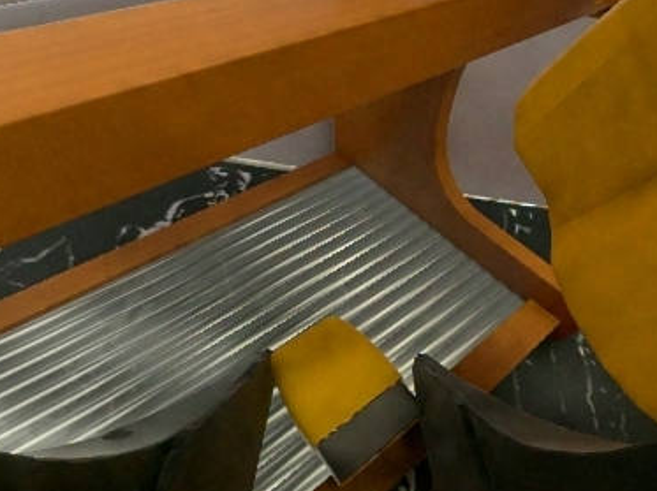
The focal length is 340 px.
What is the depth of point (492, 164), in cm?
25.3
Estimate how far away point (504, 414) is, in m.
0.083
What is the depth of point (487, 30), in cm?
5.4
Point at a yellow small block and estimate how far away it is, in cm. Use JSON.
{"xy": [361, 391], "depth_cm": 12.8}
